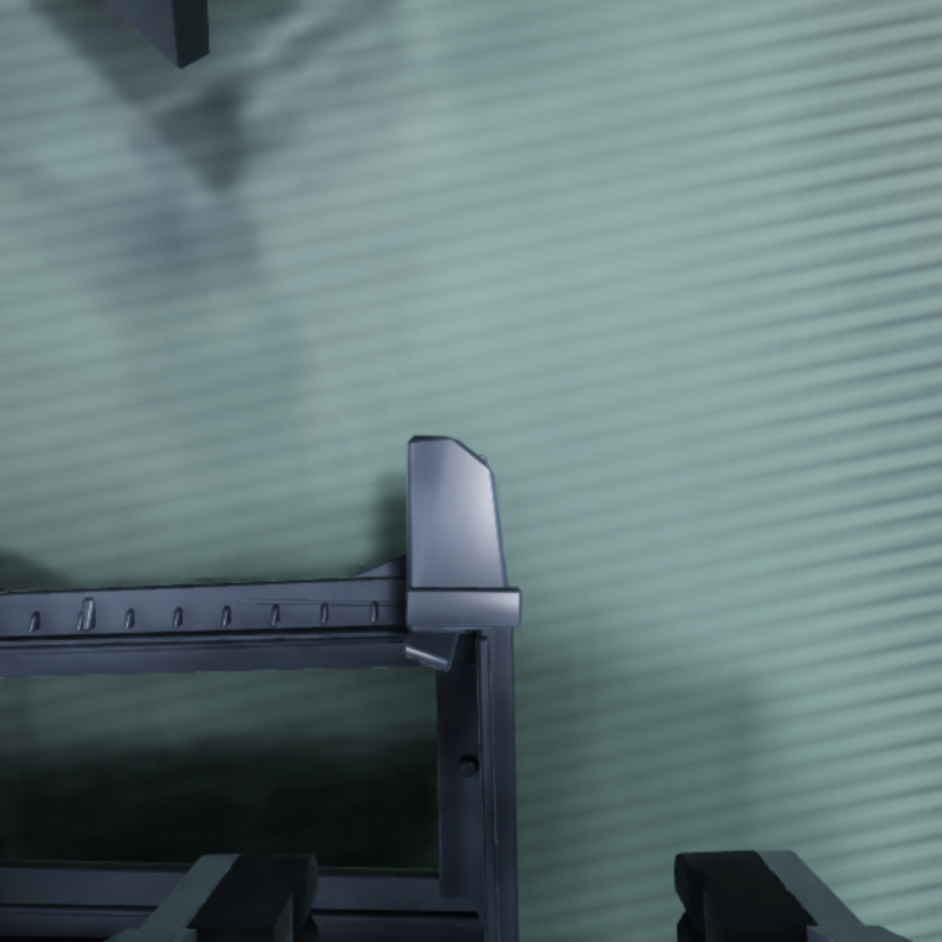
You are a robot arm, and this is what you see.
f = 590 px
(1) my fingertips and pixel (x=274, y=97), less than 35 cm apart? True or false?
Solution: true
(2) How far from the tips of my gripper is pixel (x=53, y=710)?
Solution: 13.9 cm
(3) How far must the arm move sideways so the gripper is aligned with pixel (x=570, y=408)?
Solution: 2.2 cm to the right
